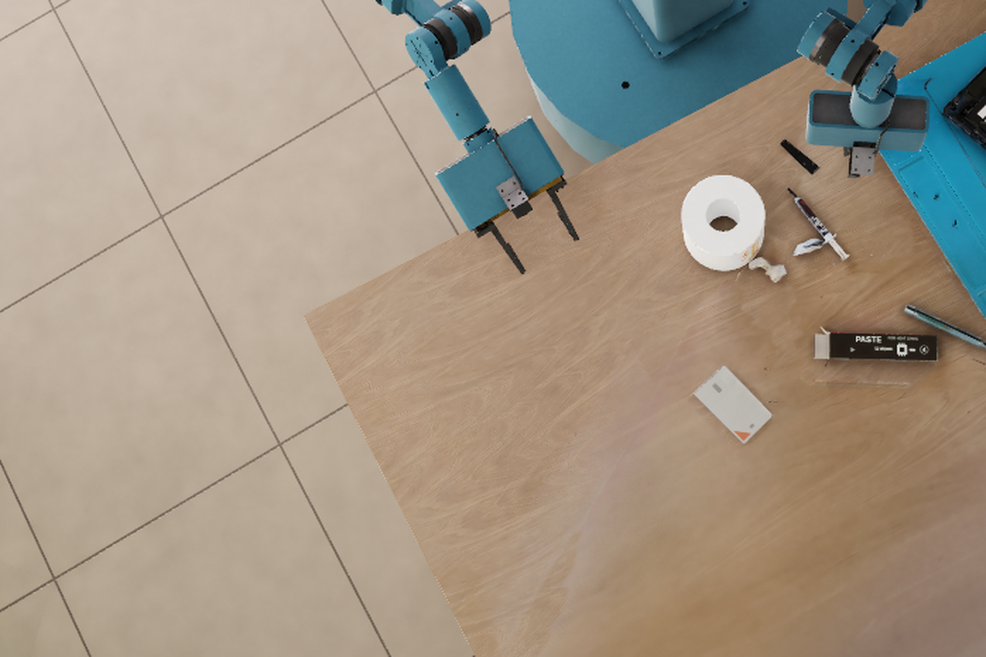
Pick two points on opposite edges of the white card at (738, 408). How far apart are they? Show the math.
Physical span ~ 8.8 cm
Opposite edges: (709, 379), (759, 429)
Span in the image = sqrt((759 - 709)**2 + (429 - 379)**2) = 71 px
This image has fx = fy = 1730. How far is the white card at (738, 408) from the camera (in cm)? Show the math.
Depth = focal length * physical span / span in the image = 1730 * 8.8 / 71 = 214.4 cm
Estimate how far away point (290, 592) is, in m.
2.921
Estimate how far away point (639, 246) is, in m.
2.261
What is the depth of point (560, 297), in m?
2.255
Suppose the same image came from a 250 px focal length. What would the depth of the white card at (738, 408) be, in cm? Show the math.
Depth = focal length * physical span / span in the image = 250 * 8.8 / 71 = 31.0 cm
